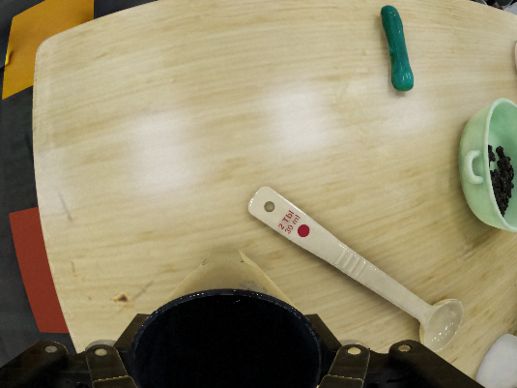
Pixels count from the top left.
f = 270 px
- Pick whichever of the teal green rod at pixel column 397, row 37 and the beige spoon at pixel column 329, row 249 is closer to the fingertips.
= beige spoon
- In the gripper frame, how far must I translate up or down so I'm aligned with the light green bowl at pixel column 496, row 118, in mm? Just the number. Use signs: + is down.
= -154
- What's the approach distance from the fingertips to the light green bowl at pixel column 496, row 118, in mm? Just the number.
= 87
- how far left or right do the fingers have to go to be in line with the light green bowl at pixel column 496, row 118
Give it in mm. Just the number. Use signs: + is left.
= -353
